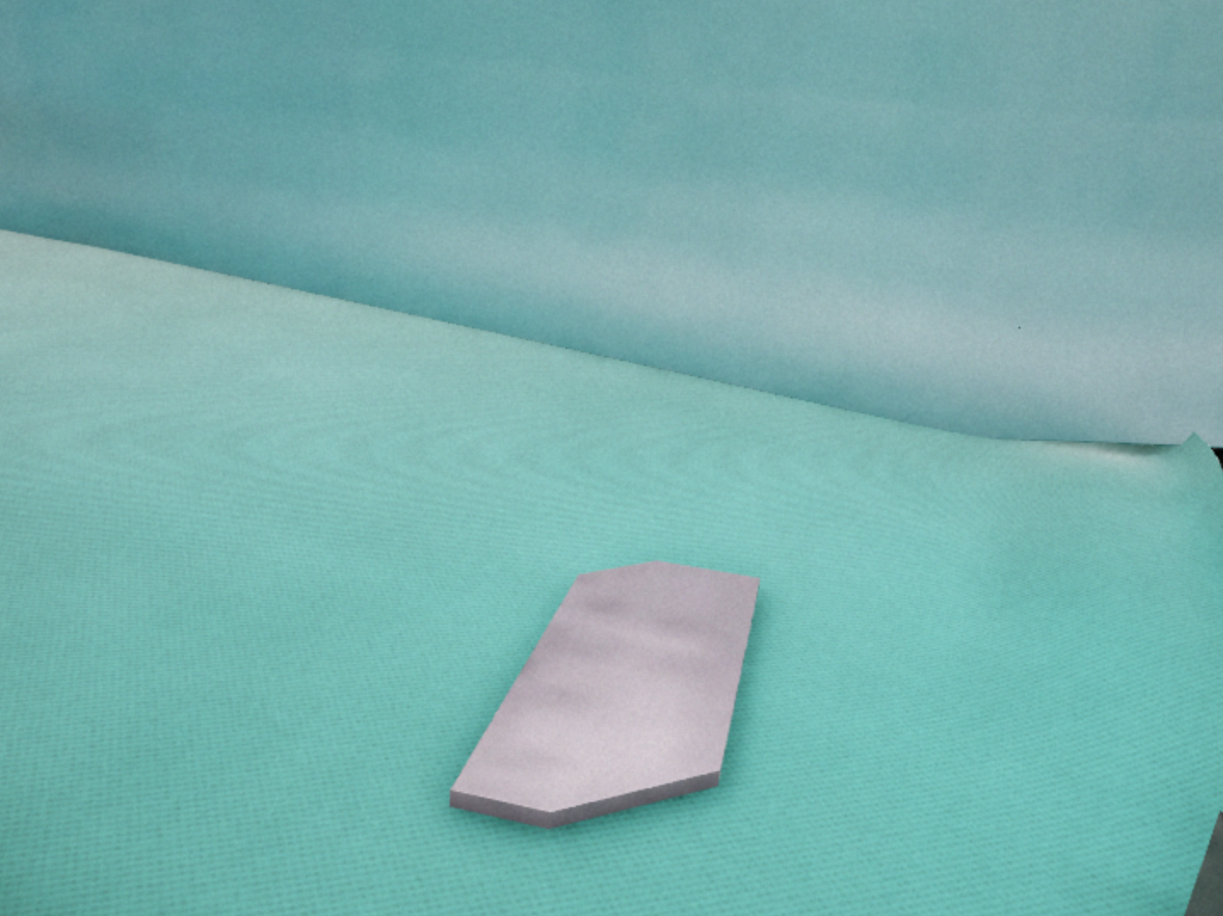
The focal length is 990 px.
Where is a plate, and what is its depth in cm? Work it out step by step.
Pixel: (607, 717)
Endpoints: (519, 675), (732, 719)
Size in pixels = sqrt((732 - 519)^2 + (719 - 675)^2) = 217 px
Physical size: about 4.5 cm
Depth = focal length * physical size / size in pixels = 990 * 4.5 / 217 = 20.5 cm
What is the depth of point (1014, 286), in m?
0.401
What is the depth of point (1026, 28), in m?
0.387
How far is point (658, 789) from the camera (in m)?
0.181
